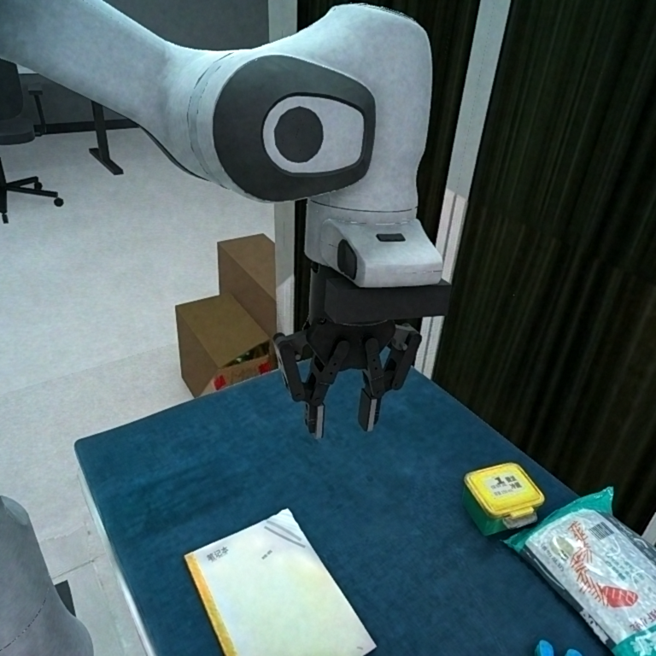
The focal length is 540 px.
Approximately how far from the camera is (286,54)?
328 millimetres

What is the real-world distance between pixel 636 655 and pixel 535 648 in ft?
0.338

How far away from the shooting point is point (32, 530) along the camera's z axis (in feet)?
1.493

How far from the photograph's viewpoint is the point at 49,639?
485 mm

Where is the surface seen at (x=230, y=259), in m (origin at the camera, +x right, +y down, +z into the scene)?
(-0.356, -0.250, 1.964)

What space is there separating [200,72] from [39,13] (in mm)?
99

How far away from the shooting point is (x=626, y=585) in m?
0.634

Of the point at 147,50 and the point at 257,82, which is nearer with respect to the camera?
the point at 257,82

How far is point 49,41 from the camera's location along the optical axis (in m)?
0.342

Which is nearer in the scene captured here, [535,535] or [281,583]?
[281,583]

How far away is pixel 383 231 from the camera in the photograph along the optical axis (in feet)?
1.293

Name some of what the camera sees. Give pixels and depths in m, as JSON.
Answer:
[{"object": "yellow lidded food box", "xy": [484, 519], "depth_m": 0.727}, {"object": "white notepad", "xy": [284, 576], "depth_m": 0.663}]

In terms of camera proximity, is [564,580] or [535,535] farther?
[535,535]

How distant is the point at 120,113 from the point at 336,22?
0.560 ft

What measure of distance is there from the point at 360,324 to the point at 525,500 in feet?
1.468

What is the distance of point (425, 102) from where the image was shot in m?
0.383

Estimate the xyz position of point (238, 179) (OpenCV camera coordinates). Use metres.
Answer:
(-0.056, -0.093, 0.338)

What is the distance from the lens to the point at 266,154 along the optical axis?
0.324 meters
